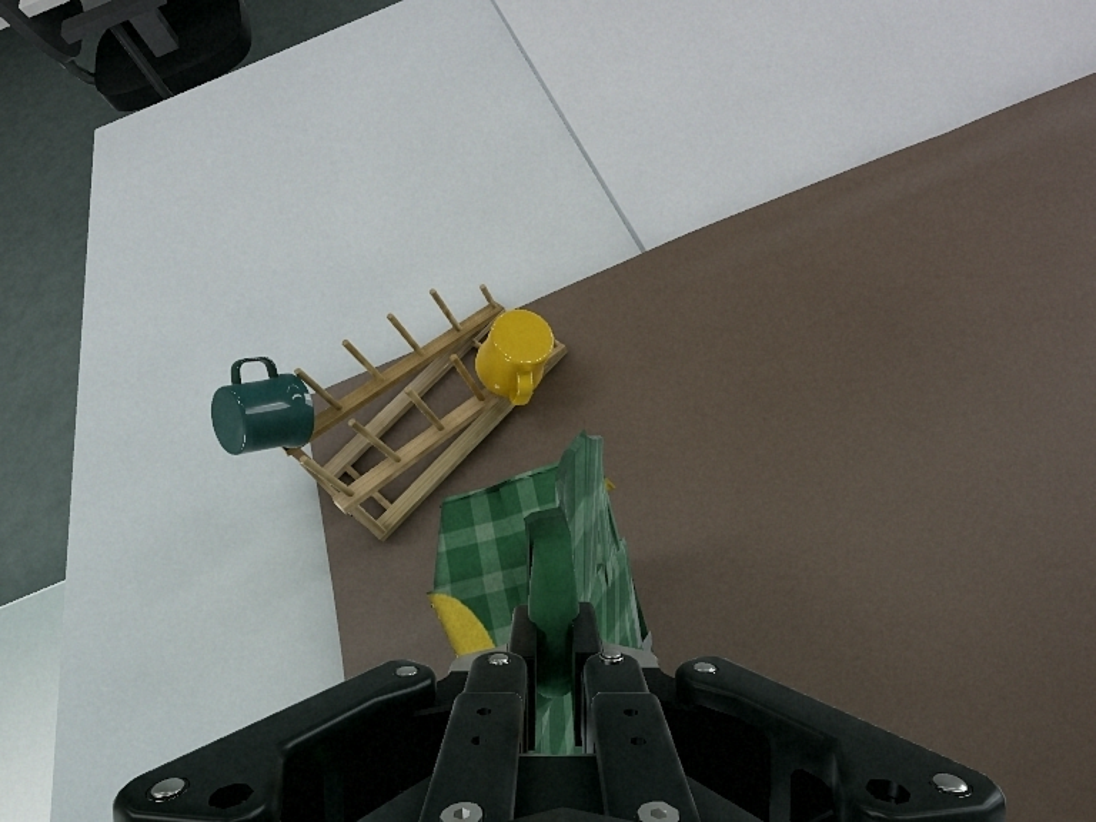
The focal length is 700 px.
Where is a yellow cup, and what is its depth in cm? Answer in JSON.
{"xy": [505, 363], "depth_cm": 71.0}
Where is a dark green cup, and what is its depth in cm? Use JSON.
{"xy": [288, 410], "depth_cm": 67.2}
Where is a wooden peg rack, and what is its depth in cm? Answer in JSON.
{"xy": [366, 485], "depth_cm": 68.6}
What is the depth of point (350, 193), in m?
1.06
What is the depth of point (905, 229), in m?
0.81
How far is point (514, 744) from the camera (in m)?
0.11
